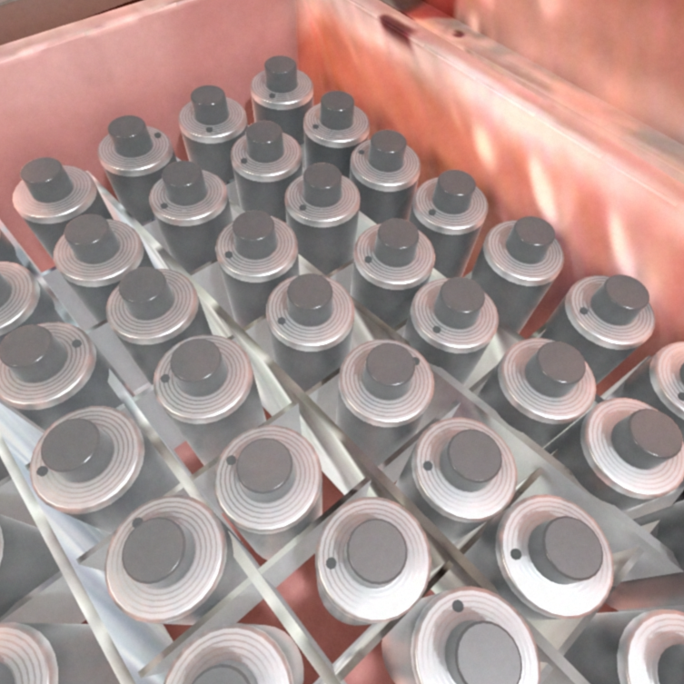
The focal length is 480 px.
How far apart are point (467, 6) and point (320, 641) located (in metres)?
0.292

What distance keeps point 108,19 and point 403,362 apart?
202mm

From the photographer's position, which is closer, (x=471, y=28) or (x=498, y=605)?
(x=498, y=605)

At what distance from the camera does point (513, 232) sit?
7.64 inches

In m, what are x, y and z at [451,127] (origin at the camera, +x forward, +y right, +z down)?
(0.223, 0.051, -0.100)

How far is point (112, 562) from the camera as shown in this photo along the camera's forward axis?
13.5 centimetres

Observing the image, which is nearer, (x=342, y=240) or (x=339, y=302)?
(x=339, y=302)

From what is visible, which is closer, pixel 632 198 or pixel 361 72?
pixel 632 198

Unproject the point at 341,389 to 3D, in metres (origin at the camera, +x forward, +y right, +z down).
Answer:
(0.166, 0.000, 0.016)

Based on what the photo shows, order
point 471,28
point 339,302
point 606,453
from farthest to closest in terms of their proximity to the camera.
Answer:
point 471,28
point 339,302
point 606,453

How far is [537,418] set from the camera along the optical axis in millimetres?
164

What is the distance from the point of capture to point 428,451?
15.5cm

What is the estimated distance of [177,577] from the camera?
0.426ft

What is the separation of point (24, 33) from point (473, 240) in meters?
0.237

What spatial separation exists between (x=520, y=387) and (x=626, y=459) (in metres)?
0.039

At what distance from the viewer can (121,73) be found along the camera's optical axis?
227mm

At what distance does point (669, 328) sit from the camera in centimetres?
19.0

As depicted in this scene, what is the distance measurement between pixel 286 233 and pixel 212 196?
40mm

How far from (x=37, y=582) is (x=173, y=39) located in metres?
0.239

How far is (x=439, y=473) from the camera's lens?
151 millimetres

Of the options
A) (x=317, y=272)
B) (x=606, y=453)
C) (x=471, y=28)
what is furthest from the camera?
(x=471, y=28)

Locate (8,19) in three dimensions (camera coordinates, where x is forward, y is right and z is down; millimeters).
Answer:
(224, -156, -151)

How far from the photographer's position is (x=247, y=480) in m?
0.138
